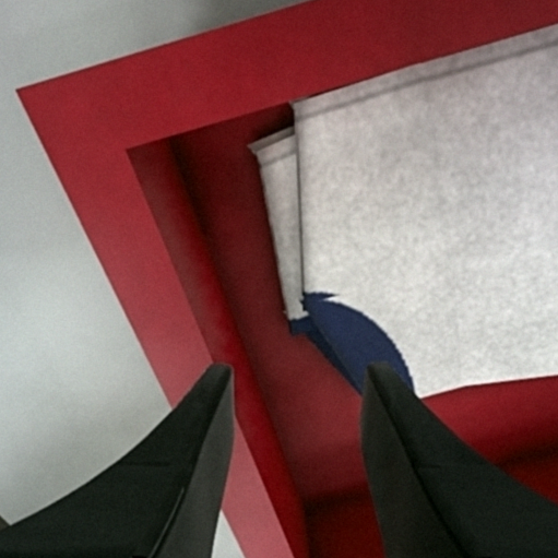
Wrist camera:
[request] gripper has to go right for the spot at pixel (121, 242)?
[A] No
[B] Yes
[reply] A
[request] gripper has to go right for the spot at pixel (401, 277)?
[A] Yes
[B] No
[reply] A
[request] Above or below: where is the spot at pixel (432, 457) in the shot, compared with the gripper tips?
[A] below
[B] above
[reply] A
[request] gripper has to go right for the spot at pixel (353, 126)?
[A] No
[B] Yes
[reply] B
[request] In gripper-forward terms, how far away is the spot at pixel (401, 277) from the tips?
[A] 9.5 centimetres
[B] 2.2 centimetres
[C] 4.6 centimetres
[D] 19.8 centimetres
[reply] A
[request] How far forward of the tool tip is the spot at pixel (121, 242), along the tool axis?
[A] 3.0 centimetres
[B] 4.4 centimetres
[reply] B
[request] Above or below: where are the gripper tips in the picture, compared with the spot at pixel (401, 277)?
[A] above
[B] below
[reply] B
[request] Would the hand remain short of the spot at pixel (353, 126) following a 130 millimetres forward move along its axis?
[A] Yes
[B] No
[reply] B
